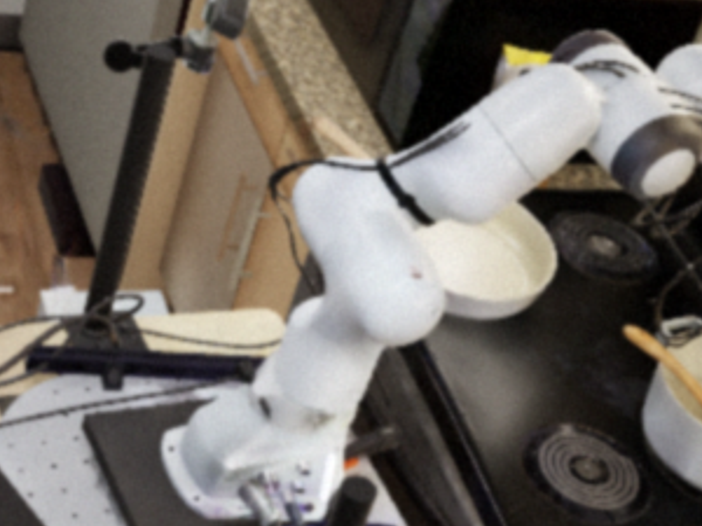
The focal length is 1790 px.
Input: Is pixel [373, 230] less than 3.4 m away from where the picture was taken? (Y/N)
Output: Y
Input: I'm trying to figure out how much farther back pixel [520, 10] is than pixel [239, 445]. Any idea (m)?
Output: 0.72 m
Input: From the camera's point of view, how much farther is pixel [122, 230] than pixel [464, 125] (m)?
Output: 0.31 m
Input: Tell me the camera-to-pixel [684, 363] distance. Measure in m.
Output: 2.47 m
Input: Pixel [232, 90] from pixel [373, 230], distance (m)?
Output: 1.49 m
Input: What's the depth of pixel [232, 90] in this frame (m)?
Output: 3.35 m
